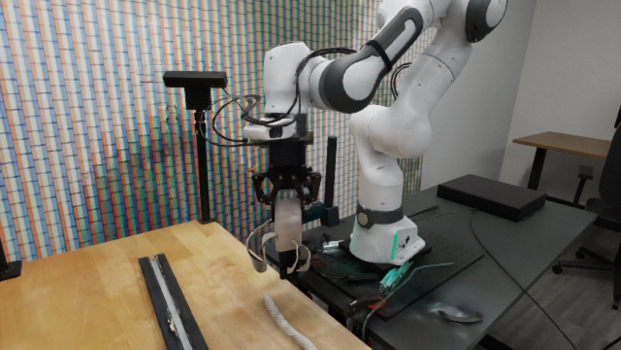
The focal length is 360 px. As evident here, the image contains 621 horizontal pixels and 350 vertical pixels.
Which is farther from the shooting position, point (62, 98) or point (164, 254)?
point (62, 98)

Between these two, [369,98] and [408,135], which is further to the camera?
[408,135]

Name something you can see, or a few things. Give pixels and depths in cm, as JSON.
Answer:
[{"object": "black channel bar", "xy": [182, 329], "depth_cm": 74.3}, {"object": "flat black box", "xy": [502, 202], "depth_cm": 132.6}, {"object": "dark grey crescent", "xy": [478, 318], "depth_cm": 78.0}, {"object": "white flexible rope", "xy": [284, 325], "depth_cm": 74.6}]

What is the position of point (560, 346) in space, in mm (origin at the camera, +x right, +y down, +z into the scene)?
(1218, 835, 1738)

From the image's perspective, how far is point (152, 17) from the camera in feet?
4.18

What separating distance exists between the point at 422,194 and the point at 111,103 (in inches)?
49.91

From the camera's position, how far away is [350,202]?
2171 mm

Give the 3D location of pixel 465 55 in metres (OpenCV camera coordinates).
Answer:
(0.371, -0.285, 0.855)

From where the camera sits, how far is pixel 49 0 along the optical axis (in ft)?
3.56

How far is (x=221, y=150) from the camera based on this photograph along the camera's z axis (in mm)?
1548

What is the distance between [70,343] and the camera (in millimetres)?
701

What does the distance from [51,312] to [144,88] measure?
0.81 metres

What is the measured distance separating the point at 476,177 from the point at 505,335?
845mm

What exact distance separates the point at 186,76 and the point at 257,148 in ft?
2.07

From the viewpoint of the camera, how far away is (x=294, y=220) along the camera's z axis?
71.3cm

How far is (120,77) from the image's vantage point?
49.05 inches

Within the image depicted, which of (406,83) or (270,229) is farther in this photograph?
(270,229)

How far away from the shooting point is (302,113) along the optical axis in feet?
2.21
